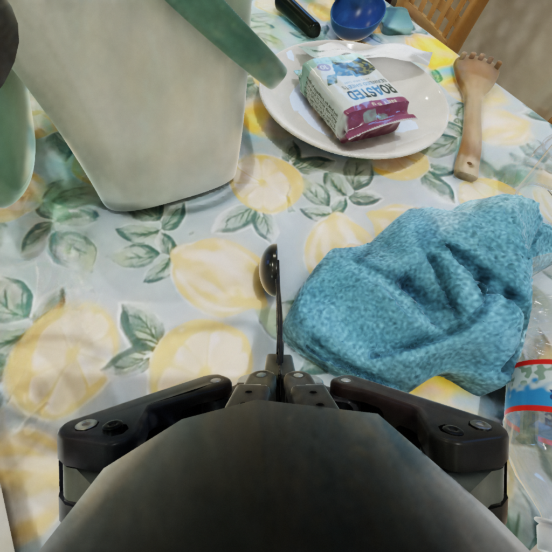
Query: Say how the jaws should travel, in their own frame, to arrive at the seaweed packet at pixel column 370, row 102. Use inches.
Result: right 3.8, up 9.0, forward 6.3
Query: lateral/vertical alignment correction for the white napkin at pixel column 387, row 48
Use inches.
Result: right 5.5, up 13.2
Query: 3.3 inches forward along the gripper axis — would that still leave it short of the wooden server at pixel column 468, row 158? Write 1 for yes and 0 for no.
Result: 1
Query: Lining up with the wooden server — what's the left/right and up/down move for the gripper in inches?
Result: right 8.3, up 7.0
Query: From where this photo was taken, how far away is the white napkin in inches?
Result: 16.0
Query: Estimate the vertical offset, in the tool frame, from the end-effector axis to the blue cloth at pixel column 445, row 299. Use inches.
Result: up 1.4
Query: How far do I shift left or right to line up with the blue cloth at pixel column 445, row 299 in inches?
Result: right 4.6
